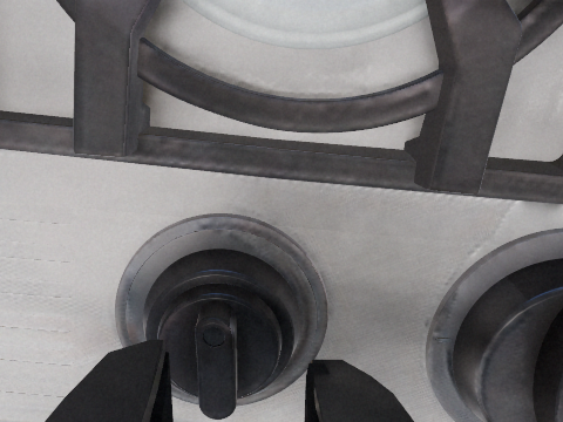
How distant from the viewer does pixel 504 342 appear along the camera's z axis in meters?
0.121

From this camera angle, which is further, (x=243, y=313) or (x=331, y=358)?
(x=331, y=358)

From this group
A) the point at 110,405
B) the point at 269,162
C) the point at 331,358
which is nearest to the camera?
the point at 110,405

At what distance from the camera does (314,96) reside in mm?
115

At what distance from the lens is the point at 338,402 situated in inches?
3.15

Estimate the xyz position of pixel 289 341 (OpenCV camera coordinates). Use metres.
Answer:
(0.002, 0.028, 0.121)

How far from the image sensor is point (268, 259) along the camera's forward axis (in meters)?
0.123

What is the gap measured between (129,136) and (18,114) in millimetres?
29

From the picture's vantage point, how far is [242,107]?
0.101 meters

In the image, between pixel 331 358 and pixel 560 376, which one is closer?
pixel 560 376

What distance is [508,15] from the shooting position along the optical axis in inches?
3.66

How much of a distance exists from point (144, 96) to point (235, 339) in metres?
0.052

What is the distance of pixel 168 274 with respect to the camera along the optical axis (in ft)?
0.392

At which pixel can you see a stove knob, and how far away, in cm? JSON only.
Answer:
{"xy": [195, 299], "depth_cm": 11.2}

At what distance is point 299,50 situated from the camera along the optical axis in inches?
4.39

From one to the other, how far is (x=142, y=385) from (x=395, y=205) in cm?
6.8

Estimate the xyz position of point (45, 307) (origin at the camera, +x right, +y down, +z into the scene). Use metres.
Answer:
(-0.055, 0.023, 0.127)

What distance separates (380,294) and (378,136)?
0.037 meters
